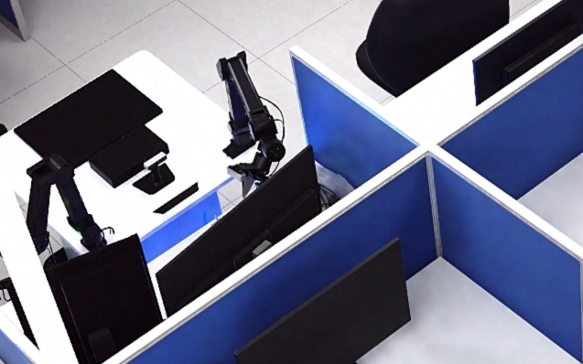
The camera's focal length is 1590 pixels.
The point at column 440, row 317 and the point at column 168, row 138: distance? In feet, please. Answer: around 4.0 feet
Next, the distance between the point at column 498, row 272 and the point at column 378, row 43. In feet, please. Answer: around 4.1 feet
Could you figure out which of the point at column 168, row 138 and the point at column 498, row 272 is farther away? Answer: the point at column 168, row 138
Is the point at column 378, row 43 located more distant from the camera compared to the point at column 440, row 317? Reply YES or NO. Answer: YES
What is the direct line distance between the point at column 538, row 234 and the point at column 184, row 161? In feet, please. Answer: around 4.8 feet
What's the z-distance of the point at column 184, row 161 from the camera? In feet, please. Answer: around 17.3 feet
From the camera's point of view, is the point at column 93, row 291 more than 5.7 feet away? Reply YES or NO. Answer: YES
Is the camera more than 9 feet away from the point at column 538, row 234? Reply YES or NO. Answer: YES
